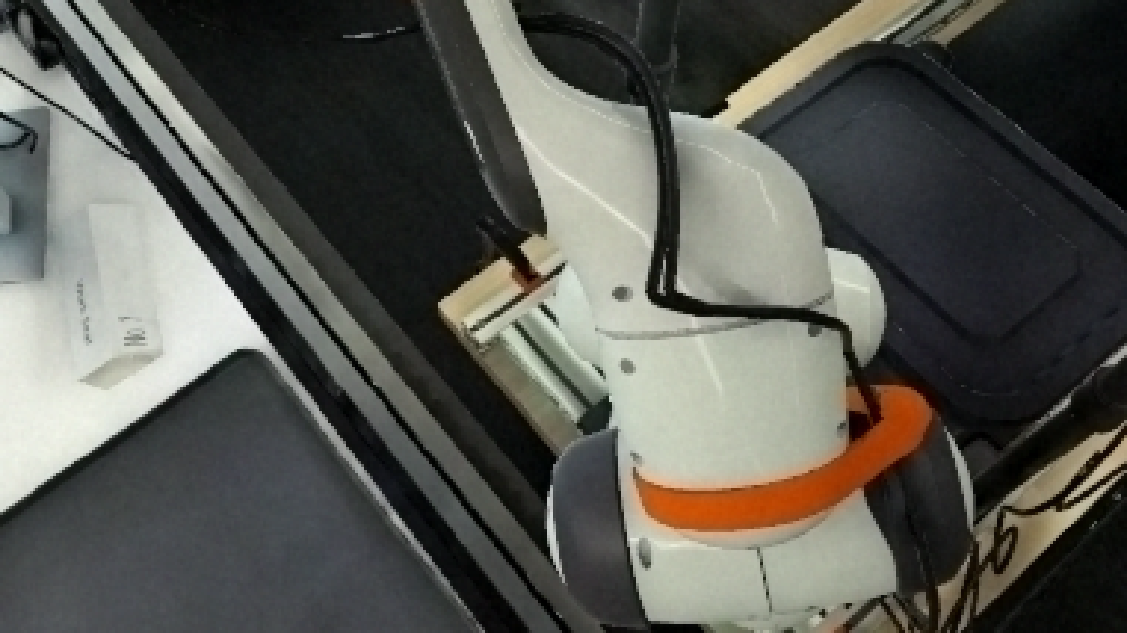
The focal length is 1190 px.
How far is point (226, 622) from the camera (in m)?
1.19
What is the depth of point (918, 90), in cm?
123.8
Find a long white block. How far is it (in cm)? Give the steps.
Position in the image: (90, 246)
Endpoints: (65, 302), (150, 288)
Apparent span = √((150 - 65)² + (302 - 288)²) = 86 px
True span ≈ 10.0 cm
Distance = focal length · true span / apparent span = 1190 · 10.0 / 86 = 138.4 cm
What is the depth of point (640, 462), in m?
0.55
